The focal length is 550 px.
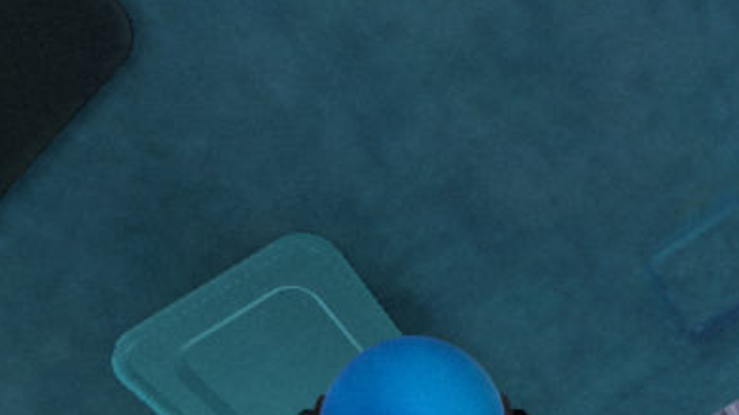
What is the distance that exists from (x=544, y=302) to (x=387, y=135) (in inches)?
4.48

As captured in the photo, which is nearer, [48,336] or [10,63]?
[10,63]

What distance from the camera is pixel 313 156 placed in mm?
235

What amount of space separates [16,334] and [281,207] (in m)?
0.132

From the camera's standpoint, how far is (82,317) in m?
0.257

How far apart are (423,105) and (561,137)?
63mm

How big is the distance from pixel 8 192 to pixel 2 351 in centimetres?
7.7

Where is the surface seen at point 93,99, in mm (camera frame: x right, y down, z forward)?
(-103, -40, 226)

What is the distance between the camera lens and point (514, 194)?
24.2 cm

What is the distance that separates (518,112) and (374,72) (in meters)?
0.062

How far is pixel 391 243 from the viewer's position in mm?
249

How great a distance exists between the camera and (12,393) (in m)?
0.270

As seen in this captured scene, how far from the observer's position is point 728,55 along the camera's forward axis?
223 mm

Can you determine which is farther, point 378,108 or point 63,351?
point 63,351

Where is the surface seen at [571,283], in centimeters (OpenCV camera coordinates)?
(10.0, 3.7, 25.8)

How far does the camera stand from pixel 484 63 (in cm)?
22.3

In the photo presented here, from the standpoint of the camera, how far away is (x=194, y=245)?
247mm

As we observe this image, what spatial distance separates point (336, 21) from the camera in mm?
218

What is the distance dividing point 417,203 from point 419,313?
5.6 centimetres

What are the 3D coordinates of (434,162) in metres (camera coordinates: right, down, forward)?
(0.029, -0.019, 0.236)

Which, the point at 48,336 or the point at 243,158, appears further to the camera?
the point at 48,336
